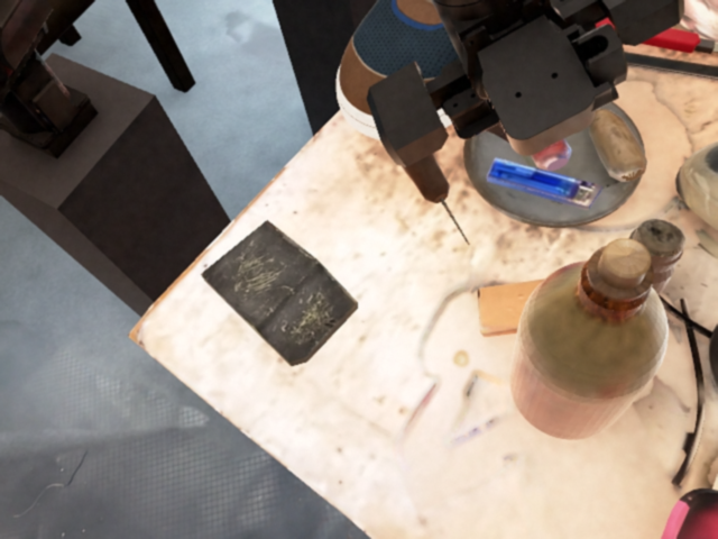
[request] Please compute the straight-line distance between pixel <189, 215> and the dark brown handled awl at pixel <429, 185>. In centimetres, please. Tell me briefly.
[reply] About 34.1 centimeters apart.
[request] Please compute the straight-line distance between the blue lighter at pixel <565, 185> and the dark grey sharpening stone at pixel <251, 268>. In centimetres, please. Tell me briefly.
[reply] About 24.3 centimeters apart.
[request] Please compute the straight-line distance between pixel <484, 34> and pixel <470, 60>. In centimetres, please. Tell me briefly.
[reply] About 1.6 centimeters apart.
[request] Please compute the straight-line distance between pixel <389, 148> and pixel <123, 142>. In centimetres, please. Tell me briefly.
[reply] About 30.5 centimeters apart.
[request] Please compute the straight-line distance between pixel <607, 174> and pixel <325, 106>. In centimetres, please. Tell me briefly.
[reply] About 67.8 centimeters apart.
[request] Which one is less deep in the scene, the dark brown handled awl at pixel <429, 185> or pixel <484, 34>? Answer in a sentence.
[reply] Pixel <484, 34> sits closer.
